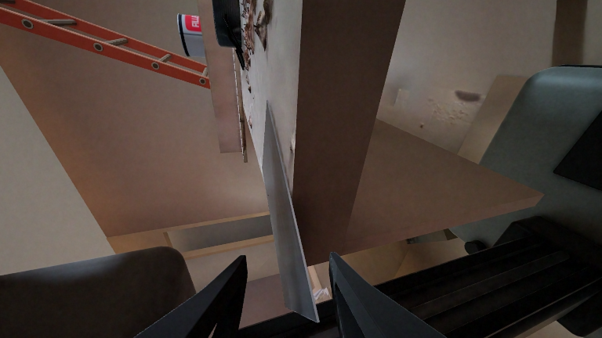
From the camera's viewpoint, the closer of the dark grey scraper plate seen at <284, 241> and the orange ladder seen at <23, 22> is the dark grey scraper plate.
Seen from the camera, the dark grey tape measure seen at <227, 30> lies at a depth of 0.30 m.
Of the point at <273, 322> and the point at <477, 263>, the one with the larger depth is the point at <477, 263>.
